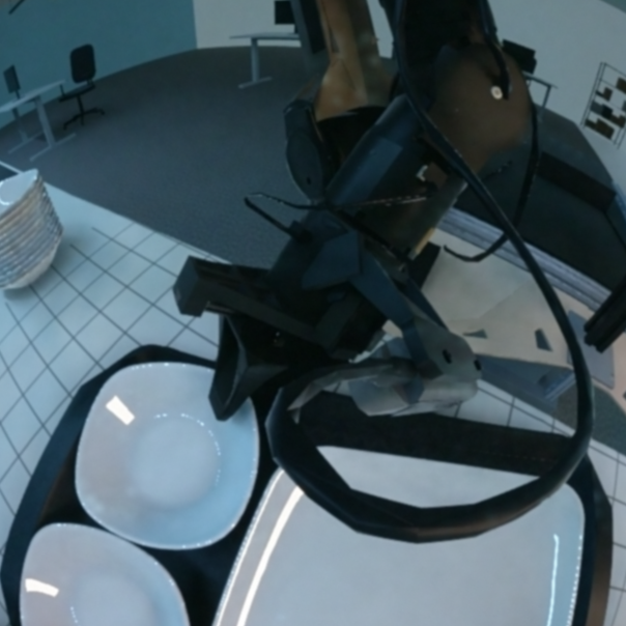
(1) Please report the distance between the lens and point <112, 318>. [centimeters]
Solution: 28.5
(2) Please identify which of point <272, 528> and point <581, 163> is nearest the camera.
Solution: point <272, 528>
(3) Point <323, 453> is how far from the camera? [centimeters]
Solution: 18.8
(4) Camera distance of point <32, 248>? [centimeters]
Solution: 27.7
